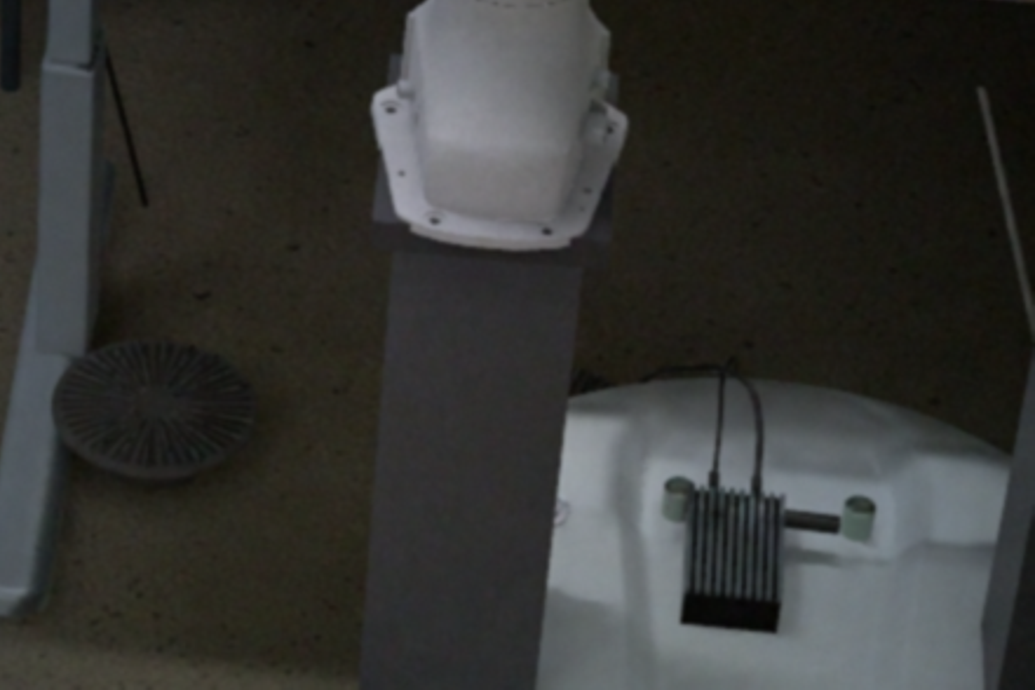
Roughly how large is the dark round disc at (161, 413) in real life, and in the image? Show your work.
True size ≈ 19.3 cm
Edge pixels: (54, 420), (257, 408)
Apparent size = √((257 − 54)² + (420 − 408)²) = 203 px
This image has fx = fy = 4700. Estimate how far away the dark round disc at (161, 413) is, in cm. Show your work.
Depth = focal length × true size ÷ apparent size = 4700 × 19.3 ÷ 203 = 446.8 cm
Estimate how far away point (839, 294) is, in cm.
472.6
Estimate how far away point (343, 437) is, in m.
4.503
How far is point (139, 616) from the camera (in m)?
4.290
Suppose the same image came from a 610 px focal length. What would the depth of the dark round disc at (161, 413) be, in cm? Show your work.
Depth = focal length × true size ÷ apparent size = 610 × 19.3 ÷ 203 = 58.0 cm
